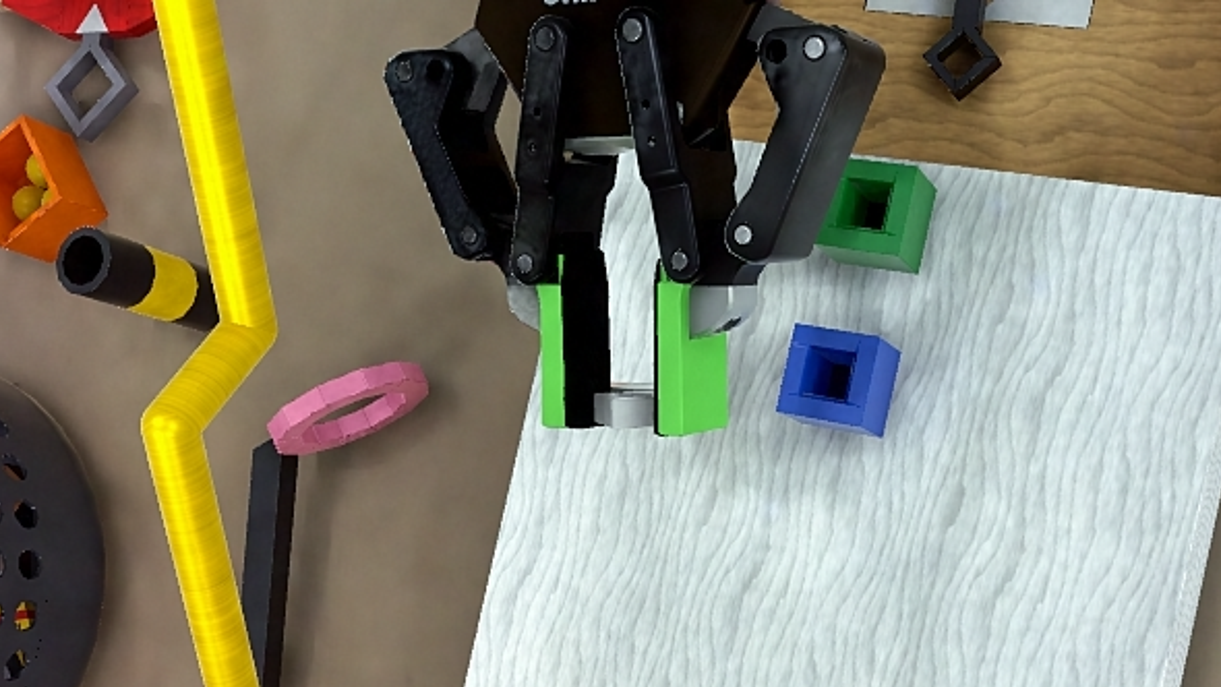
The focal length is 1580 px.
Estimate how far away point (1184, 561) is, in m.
0.462
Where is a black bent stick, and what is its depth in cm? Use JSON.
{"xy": [274, 539], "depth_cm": 60.2}
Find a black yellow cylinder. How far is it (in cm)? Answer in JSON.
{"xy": [147, 288], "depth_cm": 61.5}
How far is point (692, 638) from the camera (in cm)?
51.4
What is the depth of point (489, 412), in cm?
61.1
